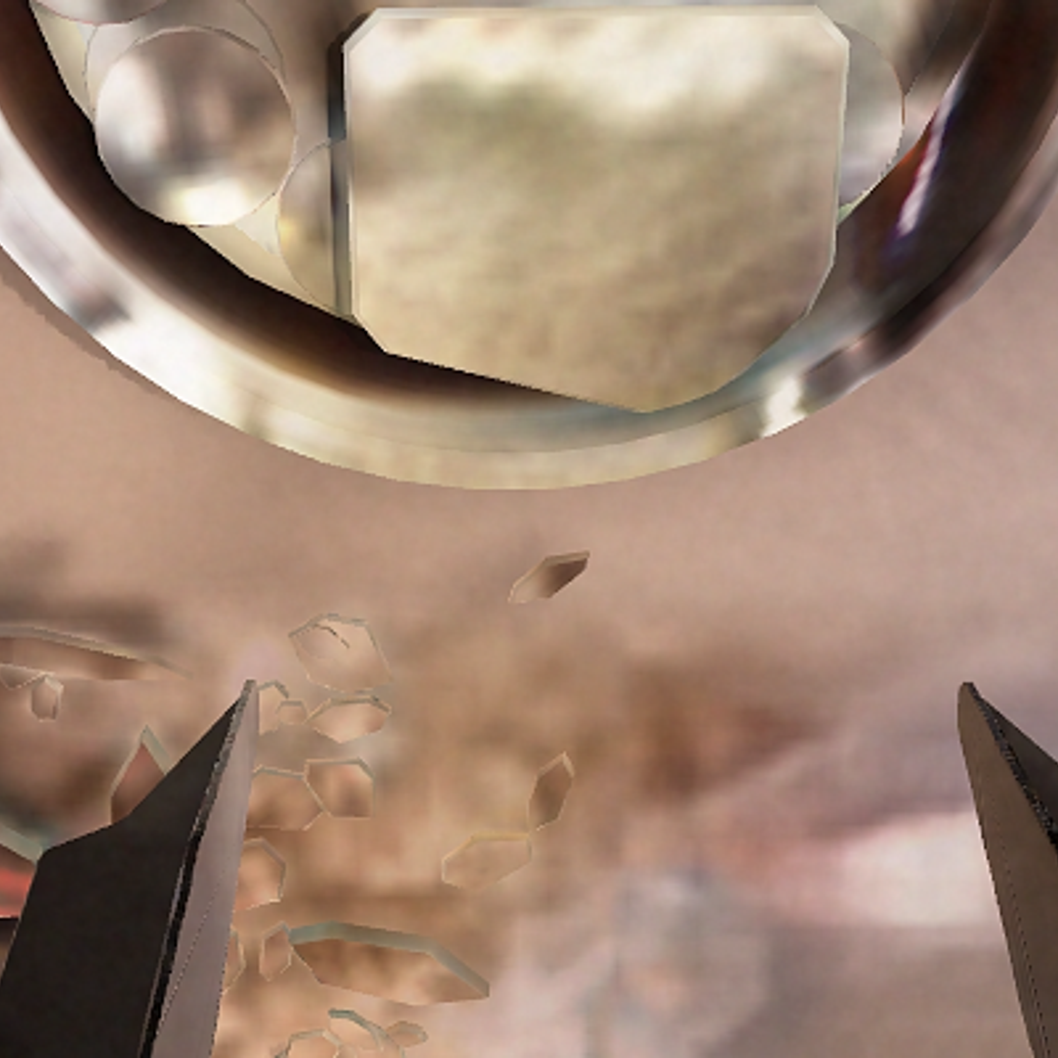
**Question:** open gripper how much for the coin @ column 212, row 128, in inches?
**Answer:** It's about 1.0in across.

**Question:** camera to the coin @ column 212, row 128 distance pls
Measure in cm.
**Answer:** Approximately 24.3cm.

